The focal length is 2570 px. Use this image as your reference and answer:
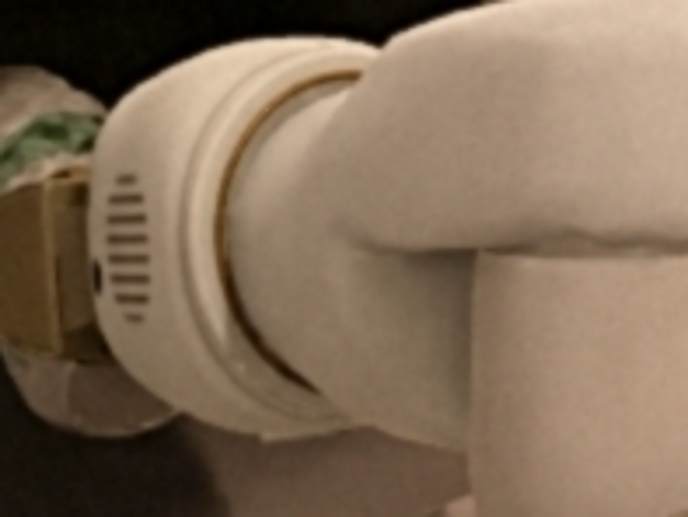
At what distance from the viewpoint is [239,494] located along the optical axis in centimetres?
77.1

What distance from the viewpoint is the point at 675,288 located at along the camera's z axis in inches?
18.59

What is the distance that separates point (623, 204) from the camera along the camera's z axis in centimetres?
47.2

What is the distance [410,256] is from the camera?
1.747 feet

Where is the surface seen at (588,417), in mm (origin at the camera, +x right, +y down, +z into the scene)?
(45, 29, 477)

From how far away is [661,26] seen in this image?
47.1 centimetres

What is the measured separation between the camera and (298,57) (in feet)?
1.935

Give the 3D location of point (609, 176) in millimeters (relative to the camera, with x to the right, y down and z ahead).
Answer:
(48, -15, 472)

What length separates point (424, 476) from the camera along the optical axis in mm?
789

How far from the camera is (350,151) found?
0.527 m

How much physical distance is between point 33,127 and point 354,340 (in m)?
0.212

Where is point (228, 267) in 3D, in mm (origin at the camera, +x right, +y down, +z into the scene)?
(-26, 2, 578)

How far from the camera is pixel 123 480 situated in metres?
0.766
